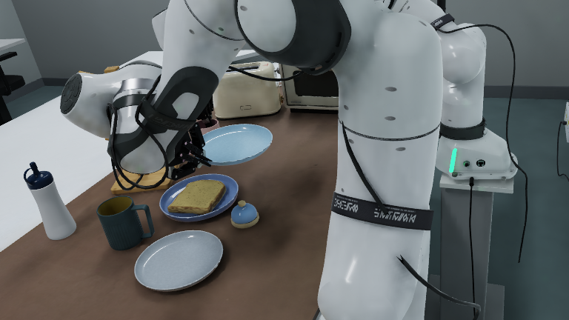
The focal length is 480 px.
1. What's farther from the viewpoint: pixel (453, 282) or the bread at (190, 197)?
pixel (453, 282)
2. Give the depth of the white bottle at (59, 214) relative to the camera.
roughly 114.4 centimeters
3. Who's farther from the camera here, the dark teal mug at (119, 227) or pixel (240, 41)?
the dark teal mug at (119, 227)
4. Please estimate how far the dark teal mug at (119, 227) lies from the white bottle at (59, 214).
roughly 19.4 centimeters
5. Tell me the distance from the viewpoint to the pale grey plate at (174, 264).
roughly 101.6 centimeters
6. What is the distance between the camera and pixel (172, 210)?
roughly 117.6 centimeters
